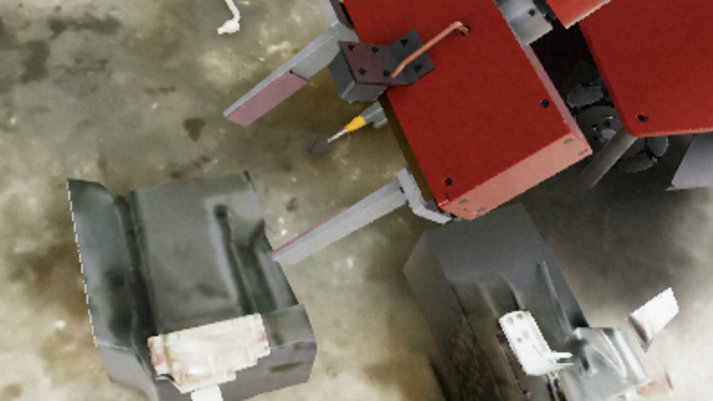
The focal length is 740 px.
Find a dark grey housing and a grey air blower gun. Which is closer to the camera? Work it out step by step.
Dark grey housing: pixel (175, 338), depth ≈ 72.3 cm
Grey air blower gun: pixel (371, 112), depth ≈ 101.6 cm
Compare the depths: 72.3 < 101.6
Answer: dark grey housing
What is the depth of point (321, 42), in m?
0.45
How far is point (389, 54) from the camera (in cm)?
39.9
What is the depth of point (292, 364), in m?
0.78
